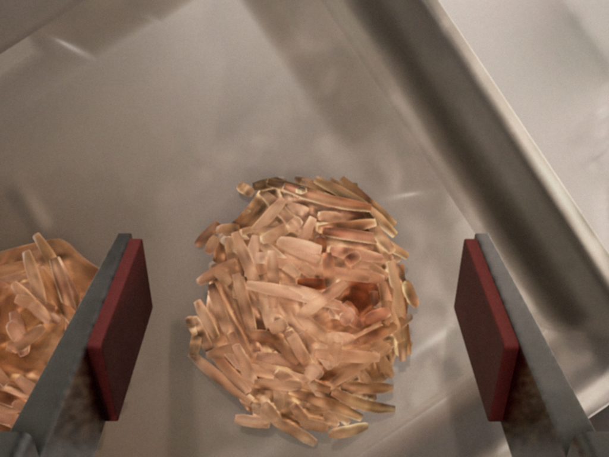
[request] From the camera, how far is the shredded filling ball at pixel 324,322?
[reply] It's about 18.9 centimeters away.
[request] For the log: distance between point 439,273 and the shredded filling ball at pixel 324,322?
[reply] I'd say 5.6 centimeters.
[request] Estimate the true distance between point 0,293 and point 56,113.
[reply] Roughly 6.5 centimeters.
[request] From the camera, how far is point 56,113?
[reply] Roughly 22.8 centimeters.
